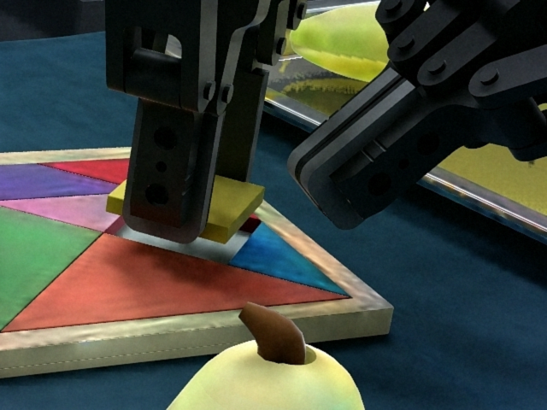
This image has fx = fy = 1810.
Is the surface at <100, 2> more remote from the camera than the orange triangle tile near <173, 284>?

yes

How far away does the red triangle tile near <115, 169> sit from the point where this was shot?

approx. 551 mm

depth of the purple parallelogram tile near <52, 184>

approx. 532 mm

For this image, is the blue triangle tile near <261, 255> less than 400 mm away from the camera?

no

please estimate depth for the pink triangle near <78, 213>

approx. 515 mm

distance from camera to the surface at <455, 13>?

approx. 466 mm

